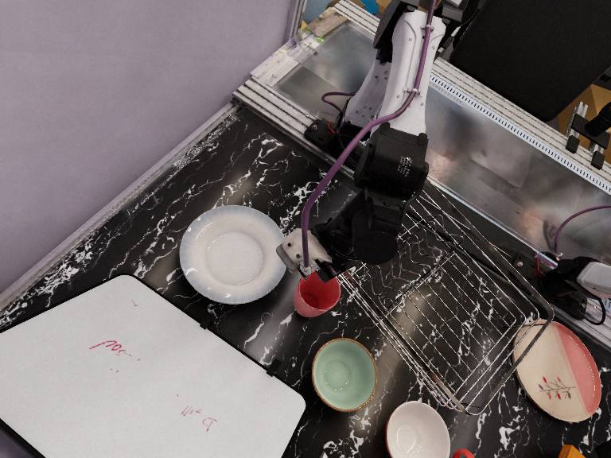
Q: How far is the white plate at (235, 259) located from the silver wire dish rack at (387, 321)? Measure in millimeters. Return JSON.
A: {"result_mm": 325}
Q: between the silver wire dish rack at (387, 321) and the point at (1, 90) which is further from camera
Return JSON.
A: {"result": "silver wire dish rack at (387, 321)"}
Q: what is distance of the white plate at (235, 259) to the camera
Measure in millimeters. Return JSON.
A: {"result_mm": 758}
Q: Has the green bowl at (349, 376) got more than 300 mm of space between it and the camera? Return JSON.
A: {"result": true}
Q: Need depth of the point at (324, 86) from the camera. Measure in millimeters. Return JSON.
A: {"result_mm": 1044}
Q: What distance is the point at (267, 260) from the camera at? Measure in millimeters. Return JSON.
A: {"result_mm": 757}
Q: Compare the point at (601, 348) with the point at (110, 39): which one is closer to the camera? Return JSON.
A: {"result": "point at (110, 39)"}
